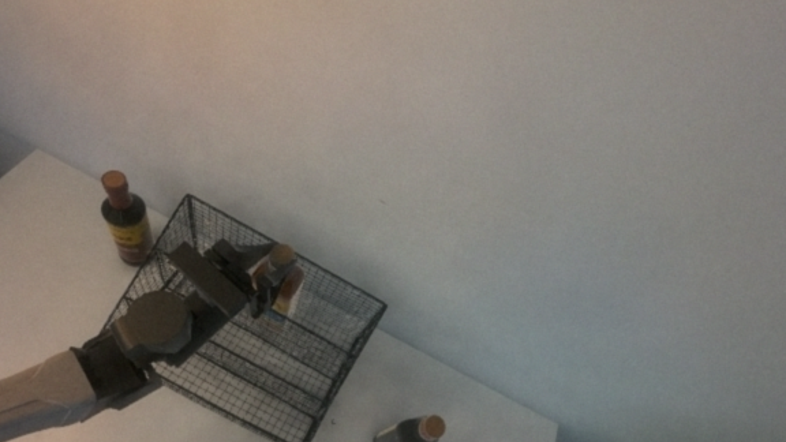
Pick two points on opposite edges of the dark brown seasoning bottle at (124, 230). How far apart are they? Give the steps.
Actual size ≈ 6.6 cm
Endpoints: (111, 236), (148, 221)
Apparent size = √((148 − 111)² + (236 − 221)²) = 40 px
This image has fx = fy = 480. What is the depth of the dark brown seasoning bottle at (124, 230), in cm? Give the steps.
Distance from the camera = focal length × actual size ÷ apparent size = 480 × 6.6 ÷ 40 = 79.2 cm
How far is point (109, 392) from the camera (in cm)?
50.7
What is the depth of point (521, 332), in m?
0.801
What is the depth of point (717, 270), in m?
0.542
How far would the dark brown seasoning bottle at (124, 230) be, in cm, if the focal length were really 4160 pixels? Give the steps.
Distance from the camera = focal length × actual size ÷ apparent size = 4160 × 6.6 ÷ 40 = 686.4 cm
